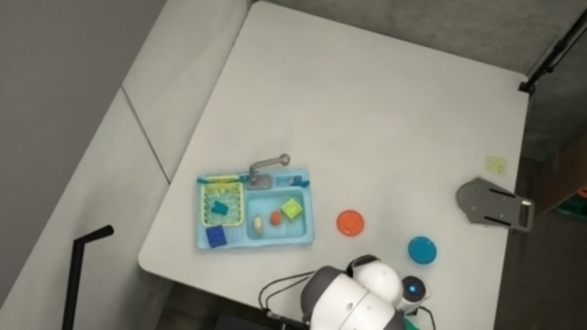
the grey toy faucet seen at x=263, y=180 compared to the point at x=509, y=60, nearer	the grey toy faucet seen at x=263, y=180
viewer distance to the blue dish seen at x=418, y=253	1.80 meters
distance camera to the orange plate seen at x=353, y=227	1.87 meters
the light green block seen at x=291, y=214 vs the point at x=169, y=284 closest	the light green block seen at x=291, y=214
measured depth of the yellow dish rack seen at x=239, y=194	1.81 meters
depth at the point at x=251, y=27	2.21 meters
